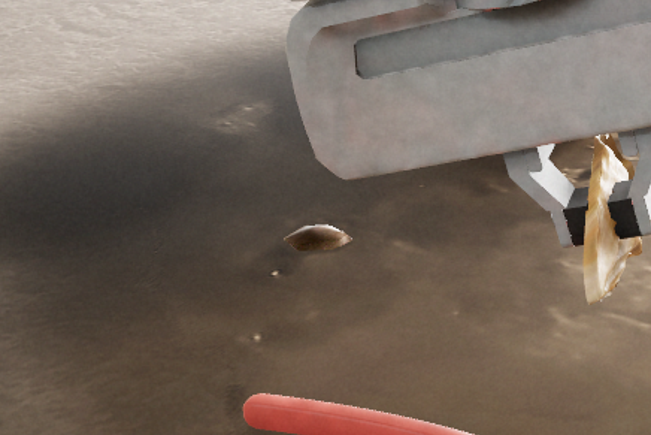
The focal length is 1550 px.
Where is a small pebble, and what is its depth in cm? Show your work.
Position in the image: (320, 241)
Opposite edges: (284, 238), (352, 238)
Apparent size = 352 - 284 = 68 px
Real size ≈ 3.2 cm
Depth = focal length * real size / apparent size = 1550 * 3.2 / 68 = 72.9 cm
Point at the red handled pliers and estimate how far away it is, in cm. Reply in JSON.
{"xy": [311, 423], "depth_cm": 56.8}
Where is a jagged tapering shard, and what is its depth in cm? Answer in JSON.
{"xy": [600, 284], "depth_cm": 56.0}
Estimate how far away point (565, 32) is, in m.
0.543
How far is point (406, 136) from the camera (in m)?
0.576
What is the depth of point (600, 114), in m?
0.550
